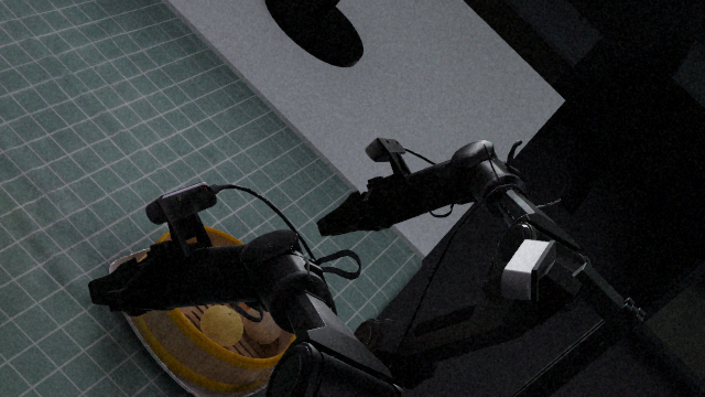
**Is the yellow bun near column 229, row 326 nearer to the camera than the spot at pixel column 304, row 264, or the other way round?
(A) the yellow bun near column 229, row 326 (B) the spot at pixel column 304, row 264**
(B) the spot at pixel column 304, row 264

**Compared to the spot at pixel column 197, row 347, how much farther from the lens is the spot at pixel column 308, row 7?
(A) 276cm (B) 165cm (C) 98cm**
(C) 98cm

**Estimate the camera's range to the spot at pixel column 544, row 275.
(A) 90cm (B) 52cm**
(A) 90cm

